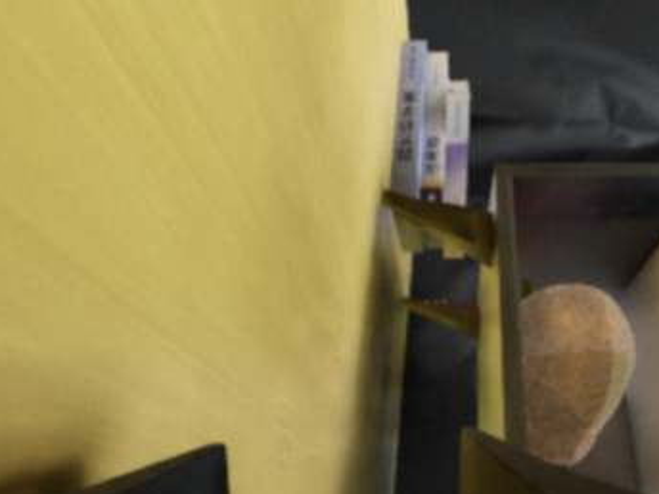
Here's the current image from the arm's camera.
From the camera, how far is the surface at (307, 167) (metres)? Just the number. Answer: 0.237
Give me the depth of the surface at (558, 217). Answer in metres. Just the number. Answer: 0.452
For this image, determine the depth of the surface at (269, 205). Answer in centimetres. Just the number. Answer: 19.0
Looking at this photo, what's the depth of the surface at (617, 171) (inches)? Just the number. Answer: 15.3
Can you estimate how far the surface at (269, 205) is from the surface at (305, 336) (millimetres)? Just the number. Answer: 80
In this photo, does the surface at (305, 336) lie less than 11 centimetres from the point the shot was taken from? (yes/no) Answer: no
